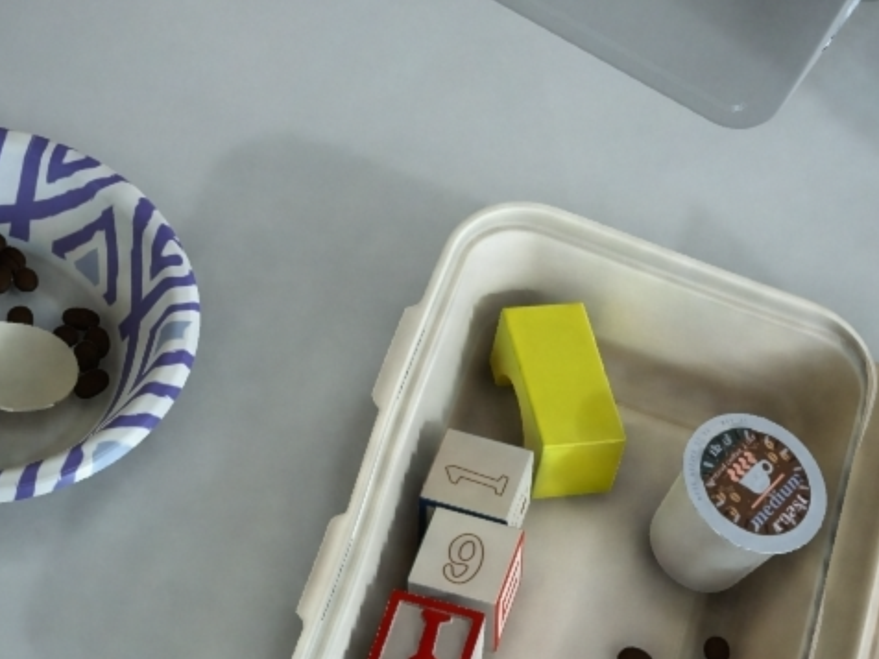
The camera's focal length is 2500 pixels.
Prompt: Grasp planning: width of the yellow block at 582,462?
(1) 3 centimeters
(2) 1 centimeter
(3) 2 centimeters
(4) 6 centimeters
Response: 1

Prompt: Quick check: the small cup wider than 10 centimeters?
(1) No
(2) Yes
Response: 1

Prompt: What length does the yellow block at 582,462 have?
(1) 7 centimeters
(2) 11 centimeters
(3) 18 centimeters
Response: 1

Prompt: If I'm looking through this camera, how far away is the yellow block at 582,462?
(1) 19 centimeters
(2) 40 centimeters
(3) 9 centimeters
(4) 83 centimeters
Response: 4

